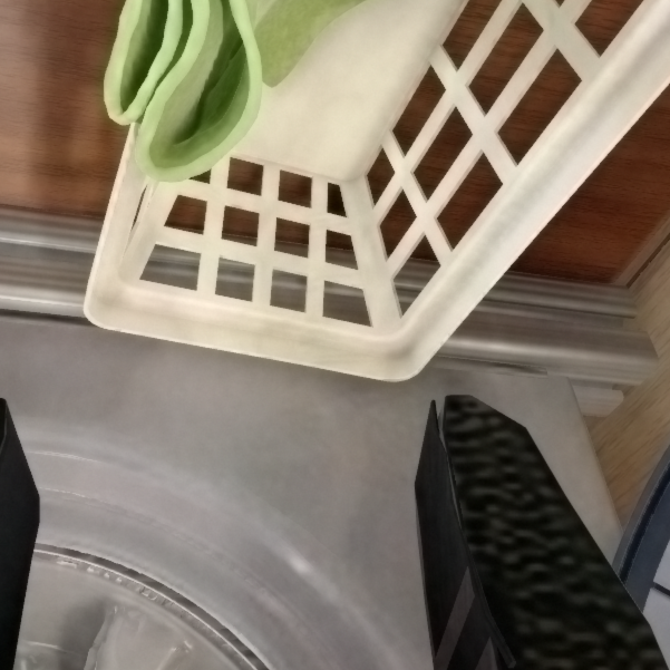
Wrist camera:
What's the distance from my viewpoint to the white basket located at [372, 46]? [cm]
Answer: 21.3
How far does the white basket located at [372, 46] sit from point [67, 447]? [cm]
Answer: 14.4
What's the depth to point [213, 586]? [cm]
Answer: 22.8
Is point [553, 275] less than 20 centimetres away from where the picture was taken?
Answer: no
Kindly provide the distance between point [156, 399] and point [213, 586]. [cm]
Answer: 5.8
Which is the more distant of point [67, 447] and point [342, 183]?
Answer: point [342, 183]
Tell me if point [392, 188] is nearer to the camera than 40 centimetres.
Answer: yes
